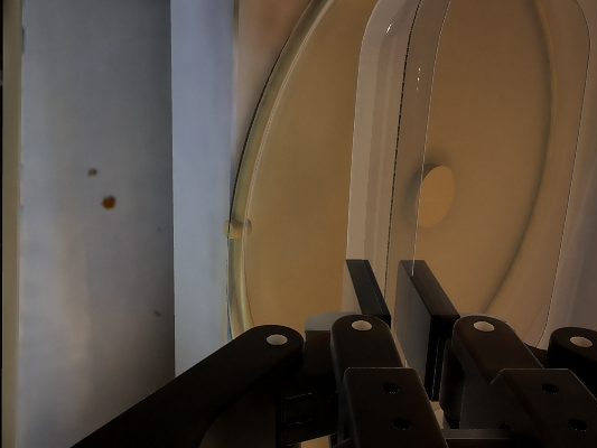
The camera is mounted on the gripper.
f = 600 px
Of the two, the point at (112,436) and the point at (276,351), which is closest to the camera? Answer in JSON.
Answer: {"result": "point at (112,436)"}
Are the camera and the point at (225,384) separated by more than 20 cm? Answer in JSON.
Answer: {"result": false}
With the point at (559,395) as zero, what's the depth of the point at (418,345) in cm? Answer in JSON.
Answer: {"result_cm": 5.1}
